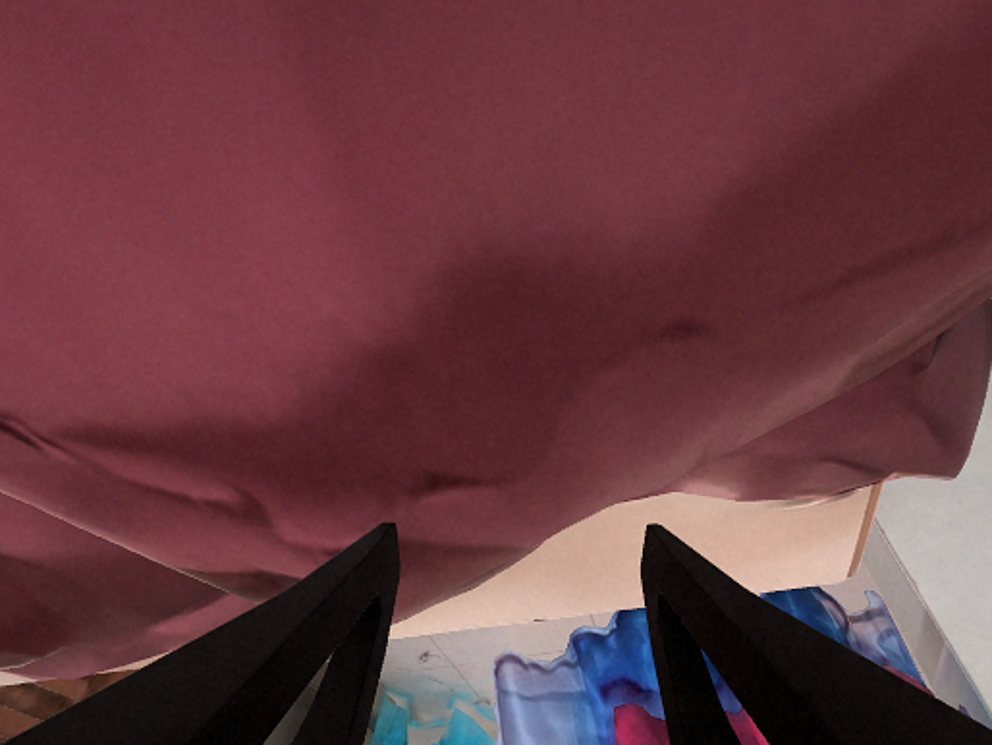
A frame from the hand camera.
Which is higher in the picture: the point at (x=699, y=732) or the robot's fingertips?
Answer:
In the picture, the robot's fingertips appear higher than the point at (x=699, y=732).
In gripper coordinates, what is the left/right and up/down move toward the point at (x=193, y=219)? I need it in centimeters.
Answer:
The in-plane displacement from the gripper axis to the point at (x=193, y=219) amounts to 5.7 cm to the left and 6.8 cm up.
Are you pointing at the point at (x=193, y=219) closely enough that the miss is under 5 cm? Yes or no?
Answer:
no
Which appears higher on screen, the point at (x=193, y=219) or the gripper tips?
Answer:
The point at (x=193, y=219) is higher in the image.
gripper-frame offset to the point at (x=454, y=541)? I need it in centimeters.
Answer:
Using the gripper's own axes, the move from the fingertips to the point at (x=454, y=541) is 2.1 cm to the left, 2.6 cm down and 3.2 cm forward.
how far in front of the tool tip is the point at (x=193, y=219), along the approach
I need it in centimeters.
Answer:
The approach-axis offset between the TCP and the point at (x=193, y=219) is 0.8 cm.
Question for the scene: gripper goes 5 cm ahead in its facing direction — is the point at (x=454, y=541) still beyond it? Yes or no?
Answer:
no
